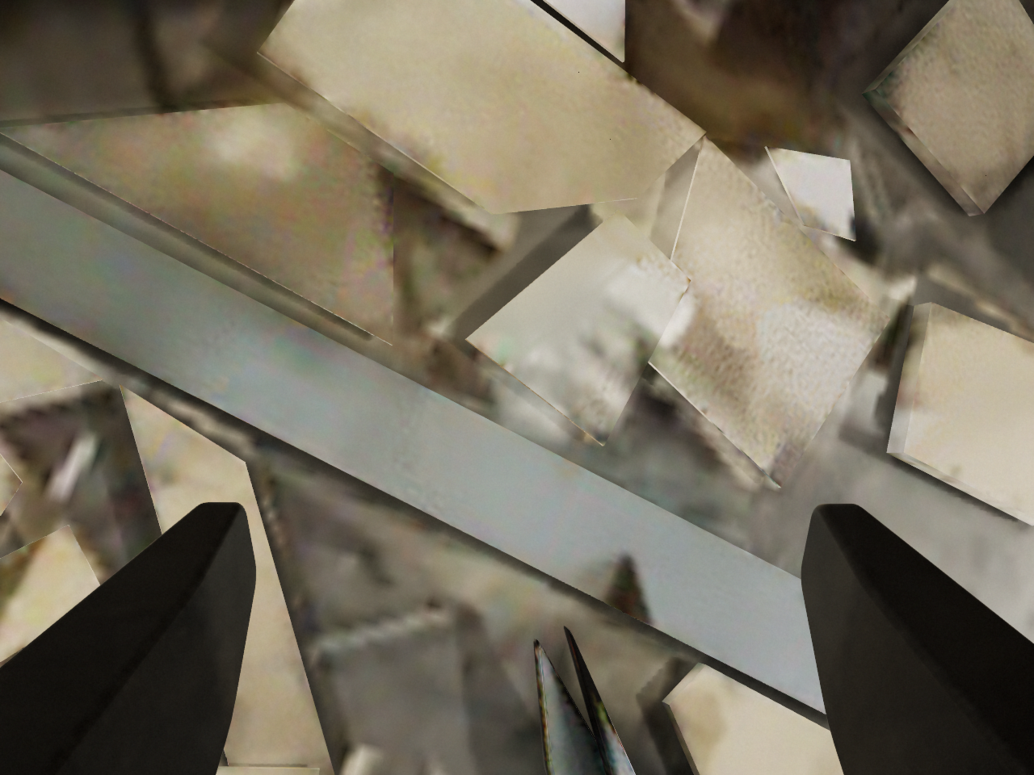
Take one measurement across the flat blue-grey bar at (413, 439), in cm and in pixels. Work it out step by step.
Real size ≈ 1.9 cm
Opposite edges: (387, 493), (437, 393)
Size in pixels = sqrt((437 - 387)^2 + (493 - 393)^2) = 112 px
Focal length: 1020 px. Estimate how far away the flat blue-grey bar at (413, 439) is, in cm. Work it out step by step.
Depth = focal length * real size / size in pixels = 1020 * 1.9 / 112 = 17.3 cm
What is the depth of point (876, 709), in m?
0.09
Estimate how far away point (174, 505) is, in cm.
16.1
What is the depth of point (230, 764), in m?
0.16
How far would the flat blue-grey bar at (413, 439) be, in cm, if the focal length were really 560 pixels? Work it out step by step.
Depth = focal length * real size / size in pixels = 560 * 1.9 / 112 = 9.5 cm
